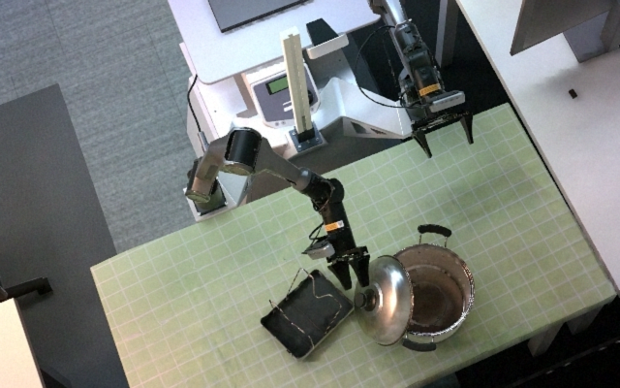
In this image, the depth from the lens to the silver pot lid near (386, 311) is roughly 2.6 m.
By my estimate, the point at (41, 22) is 4.0 m from the camera.
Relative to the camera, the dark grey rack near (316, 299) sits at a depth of 2.8 m.
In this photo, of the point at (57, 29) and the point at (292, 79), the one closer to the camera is the point at (292, 79).
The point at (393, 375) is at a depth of 2.7 m.
